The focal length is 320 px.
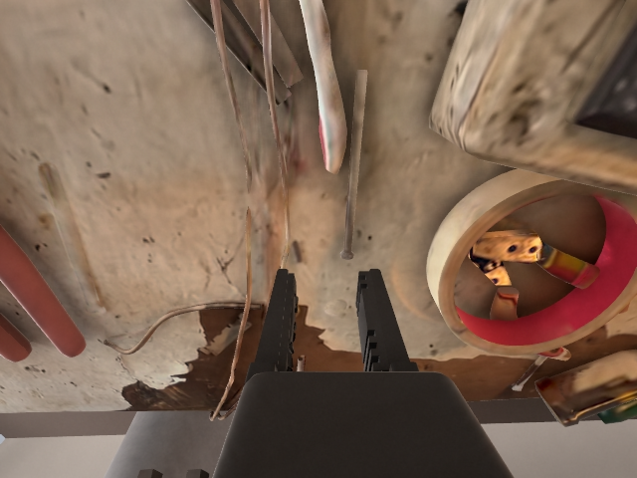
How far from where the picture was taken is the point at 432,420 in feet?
0.094

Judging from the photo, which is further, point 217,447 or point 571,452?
point 571,452

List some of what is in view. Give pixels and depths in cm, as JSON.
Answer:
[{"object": "red handled pliers", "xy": [49, 307], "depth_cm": 17.4}, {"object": "thin brown wires", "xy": [266, 46], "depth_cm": 10.4}, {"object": "thin metal rod", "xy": [348, 247], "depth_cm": 15.7}]

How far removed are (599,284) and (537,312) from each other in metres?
0.031

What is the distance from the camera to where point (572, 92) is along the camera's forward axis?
8.4cm

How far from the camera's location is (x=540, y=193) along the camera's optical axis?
124 mm

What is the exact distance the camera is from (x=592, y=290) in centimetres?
16.1

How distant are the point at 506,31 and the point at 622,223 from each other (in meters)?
0.113

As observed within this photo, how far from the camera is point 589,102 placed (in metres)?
0.083

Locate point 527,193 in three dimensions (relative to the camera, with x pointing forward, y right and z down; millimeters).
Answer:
(124, 80, -17)

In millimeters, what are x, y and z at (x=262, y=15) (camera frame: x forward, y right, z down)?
(96, -17, -66)

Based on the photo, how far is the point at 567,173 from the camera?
95 millimetres

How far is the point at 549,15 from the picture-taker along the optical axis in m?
0.075

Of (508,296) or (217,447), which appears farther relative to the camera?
(217,447)

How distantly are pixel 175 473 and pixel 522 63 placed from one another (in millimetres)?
535

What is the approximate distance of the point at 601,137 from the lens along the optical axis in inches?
3.53

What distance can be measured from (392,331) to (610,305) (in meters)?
0.132

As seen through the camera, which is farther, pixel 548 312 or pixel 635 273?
pixel 548 312
